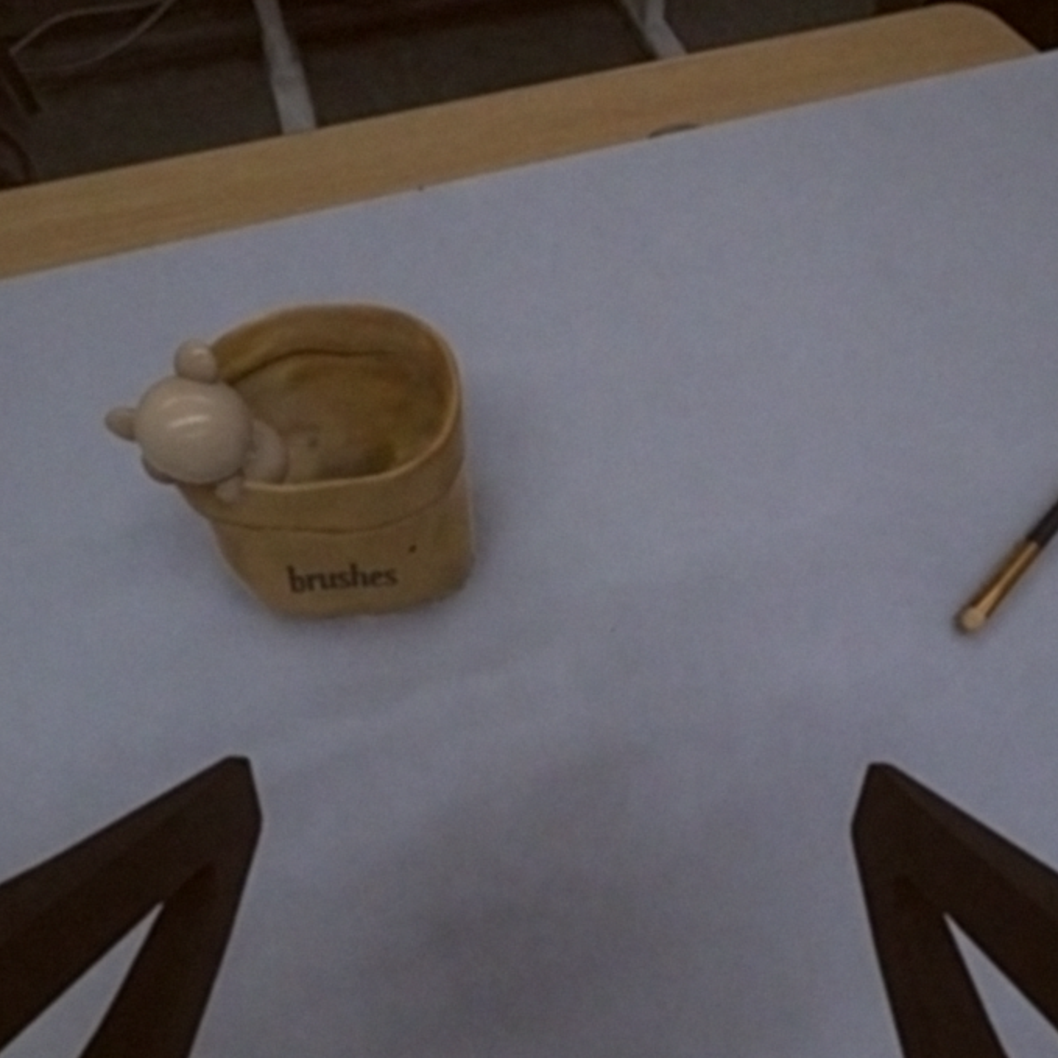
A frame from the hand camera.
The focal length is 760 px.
Planning a pinch grasp: is the yellow holder narrower than the 37 mm finger gap? Answer in JSON. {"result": false}
How far does the yellow holder lie from the point of view of this shot (millimeters)? Answer in JSON. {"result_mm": 261}
